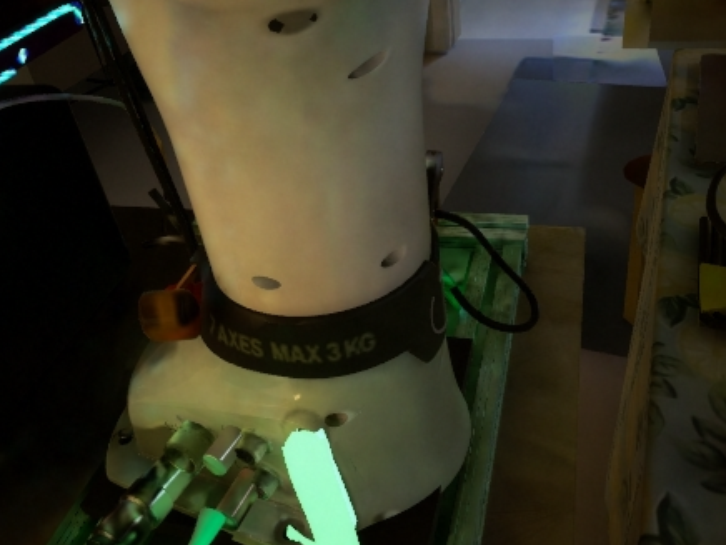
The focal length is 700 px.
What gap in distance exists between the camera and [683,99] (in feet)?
3.232

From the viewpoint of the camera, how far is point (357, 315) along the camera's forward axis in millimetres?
307

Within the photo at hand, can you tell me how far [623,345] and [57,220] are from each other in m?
1.387

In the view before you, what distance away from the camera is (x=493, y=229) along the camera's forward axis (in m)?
0.588

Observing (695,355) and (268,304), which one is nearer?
(268,304)

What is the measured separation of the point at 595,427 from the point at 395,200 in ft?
4.322

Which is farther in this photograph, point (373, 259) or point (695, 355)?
point (695, 355)

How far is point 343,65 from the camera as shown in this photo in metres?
0.223

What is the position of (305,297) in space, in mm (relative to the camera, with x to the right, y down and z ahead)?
(-25, 11, 302)

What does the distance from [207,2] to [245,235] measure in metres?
0.125

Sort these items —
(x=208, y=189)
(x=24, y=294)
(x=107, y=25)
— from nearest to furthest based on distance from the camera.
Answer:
(x=208, y=189) → (x=107, y=25) → (x=24, y=294)

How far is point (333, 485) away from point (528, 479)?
163mm

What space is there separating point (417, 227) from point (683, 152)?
0.683 meters

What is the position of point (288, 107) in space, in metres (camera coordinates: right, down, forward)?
(-0.025, -0.055, 0.233)

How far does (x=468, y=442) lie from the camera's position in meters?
0.415

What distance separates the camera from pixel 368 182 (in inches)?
10.83

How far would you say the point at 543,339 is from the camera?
1.763 feet

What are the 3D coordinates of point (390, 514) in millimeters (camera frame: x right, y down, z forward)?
(15, 129, 378)

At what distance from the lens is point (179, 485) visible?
378 millimetres

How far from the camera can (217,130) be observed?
0.249m

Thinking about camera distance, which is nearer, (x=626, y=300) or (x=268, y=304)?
(x=268, y=304)

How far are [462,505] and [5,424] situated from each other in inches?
14.10

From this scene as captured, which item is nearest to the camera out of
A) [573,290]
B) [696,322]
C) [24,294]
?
[24,294]
